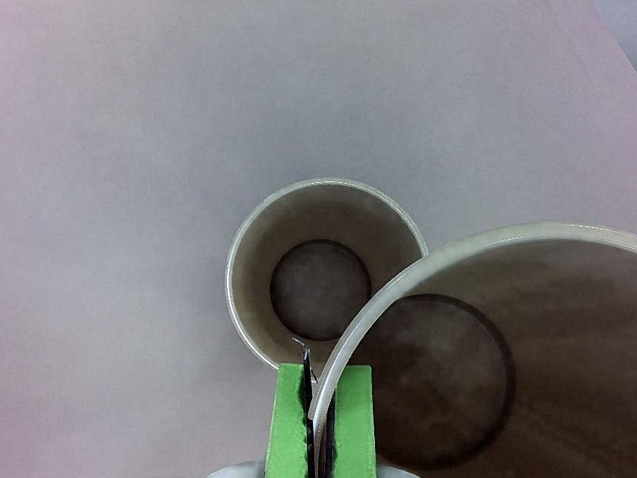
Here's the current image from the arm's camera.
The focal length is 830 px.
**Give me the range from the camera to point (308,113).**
From where the picture was taken, point (308,113) is about 526 mm away.

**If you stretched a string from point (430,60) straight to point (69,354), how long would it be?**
The Euclidean distance from point (430,60) to point (69,354) measures 291 mm.

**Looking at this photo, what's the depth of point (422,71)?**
Point (422,71) is at a depth of 530 mm.

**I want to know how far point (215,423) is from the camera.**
In camera coordinates, point (215,423) has a depth of 508 mm.

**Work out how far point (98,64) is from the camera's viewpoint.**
From where the picture was taken, point (98,64) is about 526 mm away.

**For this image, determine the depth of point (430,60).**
From the lens, point (430,60) is about 530 mm away.

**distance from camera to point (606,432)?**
Along the camera's viewing axis, point (606,432) is 220 mm out.

